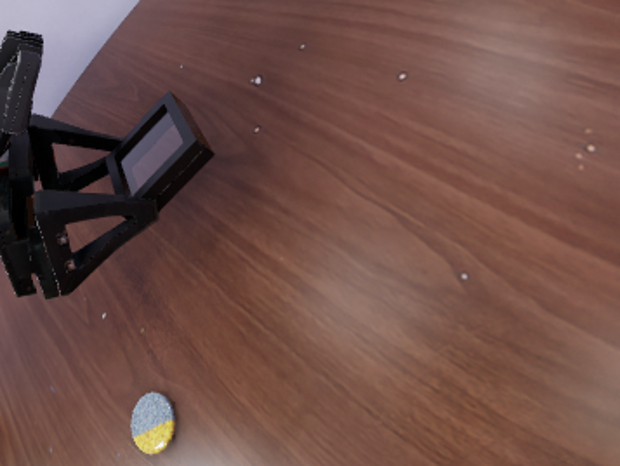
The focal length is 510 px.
Query: Which has the larger distance to the camera, pixel 339,240 or pixel 586,353?
Result: pixel 339,240
Query: Give me the range from the camera to the round yellow-gray brooch at 153,423. Use millimetres.
Result: 328 millimeters
Query: Of the small black display box at 164,141 and pixel 172,61, which is a longer way from the camera?
Result: pixel 172,61
Query: For this image, determine the depth of pixel 40,319. Use millimetres.
Result: 461 millimeters
Query: please estimate depth for pixel 256,353
Use millimetres.
Result: 314 millimeters
Query: Compute the depth of pixel 42,418 in camera coordinates. Use millimetres.
Result: 405 millimeters
Query: Measure how far the small black display box at 164,141 and the round yellow-gray brooch at 153,423 are from each other. Use millimetres.
Result: 190 millimeters
Query: Estimate the camera's range to pixel 47,53. Use millimetres.
Result: 666 millimeters
